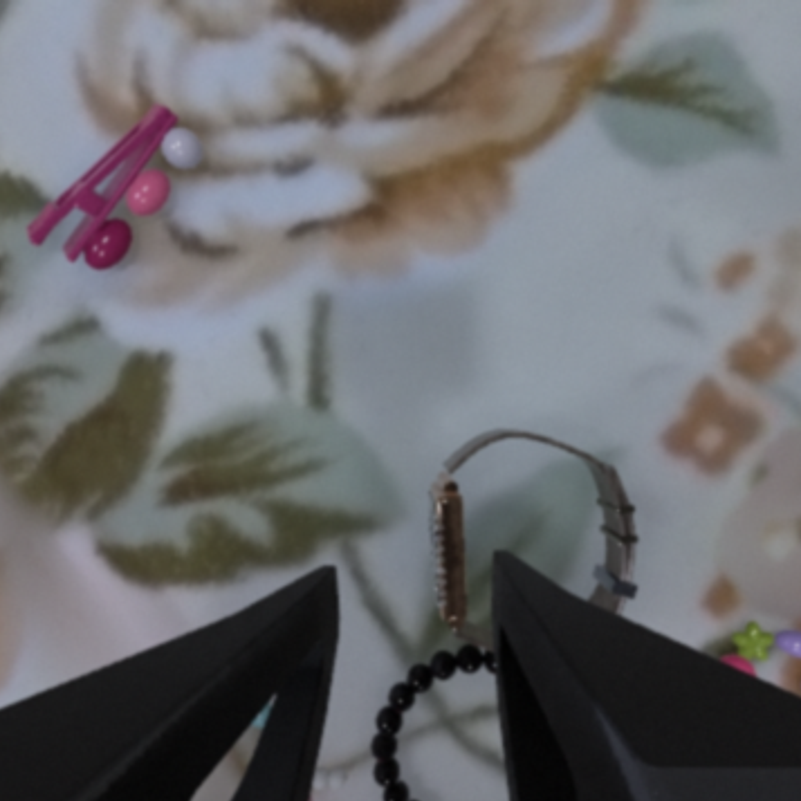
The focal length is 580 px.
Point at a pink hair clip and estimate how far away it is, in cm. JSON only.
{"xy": [142, 144], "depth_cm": 15.6}
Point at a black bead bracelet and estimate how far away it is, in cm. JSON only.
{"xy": [387, 732], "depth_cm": 16.2}
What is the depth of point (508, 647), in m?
0.10
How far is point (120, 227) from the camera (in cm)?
15.6
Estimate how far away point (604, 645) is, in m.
0.06
